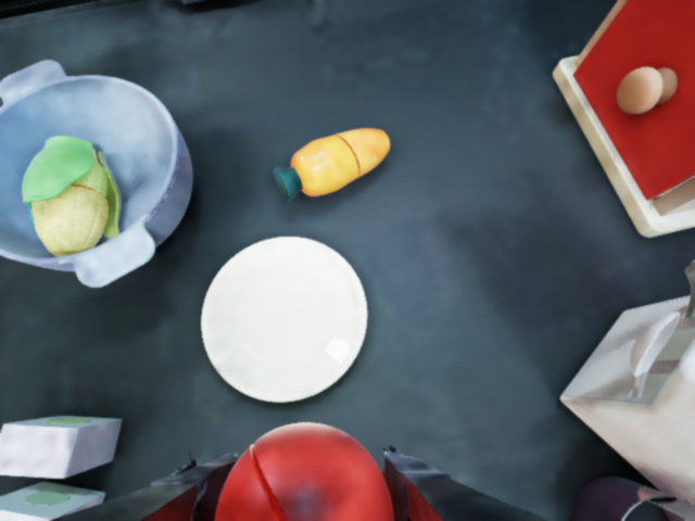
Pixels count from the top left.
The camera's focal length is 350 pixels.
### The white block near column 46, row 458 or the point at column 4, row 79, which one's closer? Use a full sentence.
When the point at column 4, row 79 and the white block near column 46, row 458 are compared by distance to the camera, the closer is the white block near column 46, row 458.

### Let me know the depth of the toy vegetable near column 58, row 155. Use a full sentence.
The camera is separated from the toy vegetable near column 58, row 155 by 8.0 inches.

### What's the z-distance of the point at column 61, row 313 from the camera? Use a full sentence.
The camera sees the point at column 61, row 313 at a depth of 8.7 inches.

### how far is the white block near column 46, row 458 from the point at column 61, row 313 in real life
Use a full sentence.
distance from the point at column 61, row 313 to the white block near column 46, row 458 is roughly 3.6 inches

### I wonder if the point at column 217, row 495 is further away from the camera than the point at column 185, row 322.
No

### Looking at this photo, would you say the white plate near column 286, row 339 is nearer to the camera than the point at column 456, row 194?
Yes

